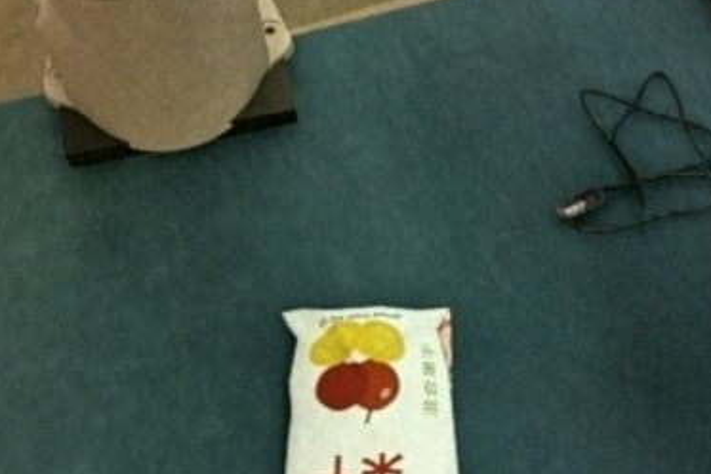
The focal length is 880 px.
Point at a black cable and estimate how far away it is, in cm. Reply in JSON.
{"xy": [593, 198], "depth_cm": 60.6}
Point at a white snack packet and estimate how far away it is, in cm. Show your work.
Location: (380, 393)
Edge pixels: (288, 443), (453, 433)
Size in pixels = √((453 - 288)² + (443 - 433)²) = 165 px
Real size ≈ 10.1 cm
Depth = focal length × real size / size in pixels = 880 × 10.1 / 165 = 53.9 cm
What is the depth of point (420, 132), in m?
0.650
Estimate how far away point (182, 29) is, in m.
0.554
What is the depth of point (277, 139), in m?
0.654
